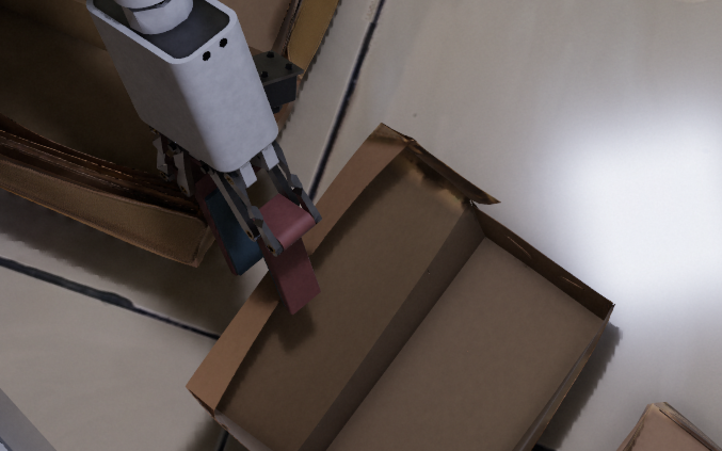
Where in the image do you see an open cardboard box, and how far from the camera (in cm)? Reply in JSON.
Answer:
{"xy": [450, 359], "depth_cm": 234.5}

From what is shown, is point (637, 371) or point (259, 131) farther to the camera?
point (637, 371)

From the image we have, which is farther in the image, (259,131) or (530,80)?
(530,80)

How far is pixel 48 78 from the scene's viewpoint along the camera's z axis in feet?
7.666

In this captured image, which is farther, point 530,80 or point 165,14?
point 530,80

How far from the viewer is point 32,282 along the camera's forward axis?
2.381 meters

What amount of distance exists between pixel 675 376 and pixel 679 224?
86 mm

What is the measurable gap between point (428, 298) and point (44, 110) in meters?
0.238

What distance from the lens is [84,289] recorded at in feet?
7.797

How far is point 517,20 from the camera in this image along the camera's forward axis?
2369mm

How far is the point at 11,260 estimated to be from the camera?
2384 millimetres

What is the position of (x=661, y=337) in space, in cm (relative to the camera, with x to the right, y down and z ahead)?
(16.8, 6.3, 233.3)

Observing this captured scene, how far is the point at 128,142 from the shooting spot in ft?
7.603

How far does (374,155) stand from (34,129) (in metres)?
0.207

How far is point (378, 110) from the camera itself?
237.1 centimetres

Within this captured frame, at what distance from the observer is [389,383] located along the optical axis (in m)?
2.347

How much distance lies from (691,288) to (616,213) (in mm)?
60

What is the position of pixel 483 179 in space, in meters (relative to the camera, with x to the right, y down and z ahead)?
(0.069, -0.026, 2.358)
